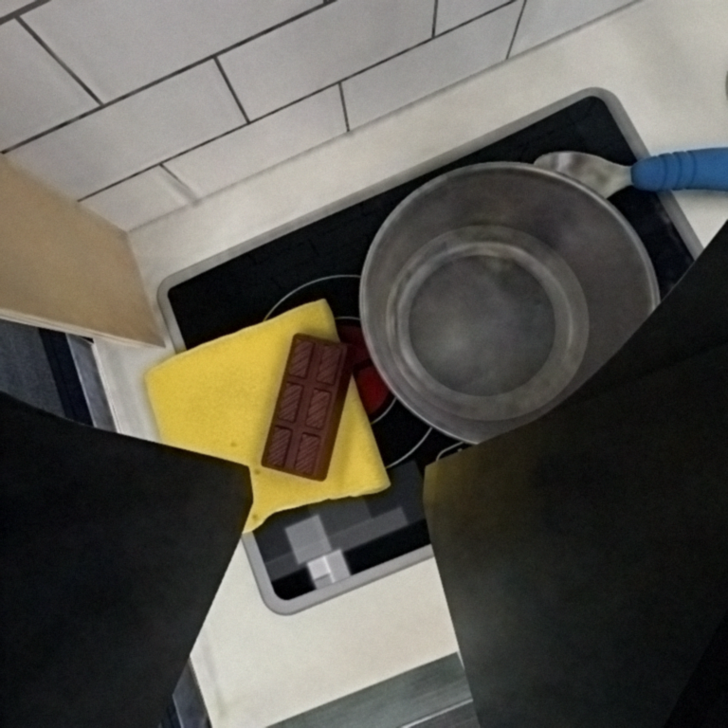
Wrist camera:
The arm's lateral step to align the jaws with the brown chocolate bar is 1.5 cm left.
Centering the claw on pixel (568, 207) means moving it 9.7 cm right and 6.5 cm up.
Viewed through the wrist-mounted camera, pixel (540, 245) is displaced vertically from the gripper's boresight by 4.7 cm up.
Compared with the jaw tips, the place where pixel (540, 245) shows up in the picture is higher.
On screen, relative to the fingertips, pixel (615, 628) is lower.
